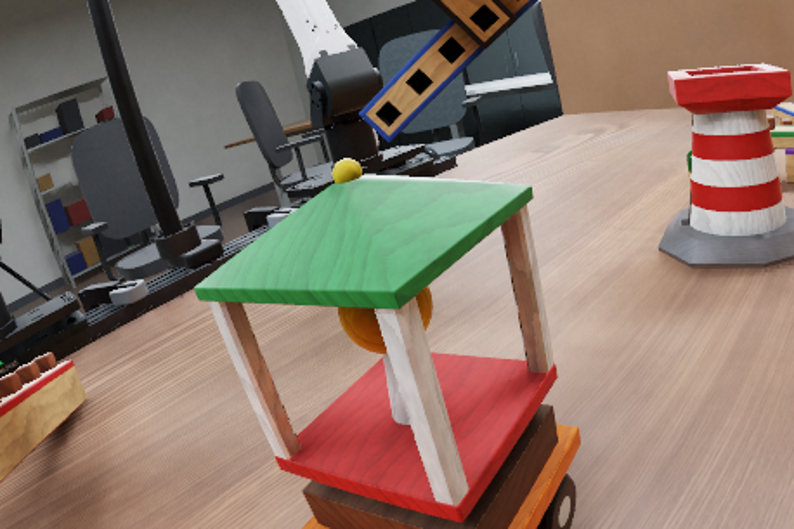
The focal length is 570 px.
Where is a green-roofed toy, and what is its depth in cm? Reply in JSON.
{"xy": [396, 247], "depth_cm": 10.6}
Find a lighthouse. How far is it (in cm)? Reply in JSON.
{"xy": [734, 177], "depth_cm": 31.6}
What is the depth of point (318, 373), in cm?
32.0
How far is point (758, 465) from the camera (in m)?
0.178
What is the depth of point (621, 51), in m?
0.970
